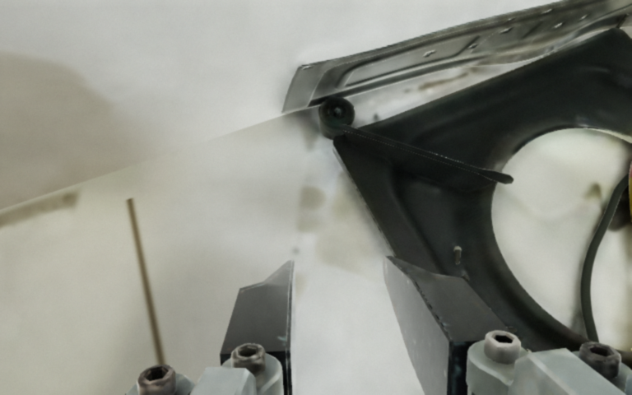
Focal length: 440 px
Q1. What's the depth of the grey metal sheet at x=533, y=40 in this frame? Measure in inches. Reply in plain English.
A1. Somewhere near 10.1 in.

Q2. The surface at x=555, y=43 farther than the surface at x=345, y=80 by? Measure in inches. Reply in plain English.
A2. It's 2.2 in deeper.

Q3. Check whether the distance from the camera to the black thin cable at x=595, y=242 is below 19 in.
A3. yes

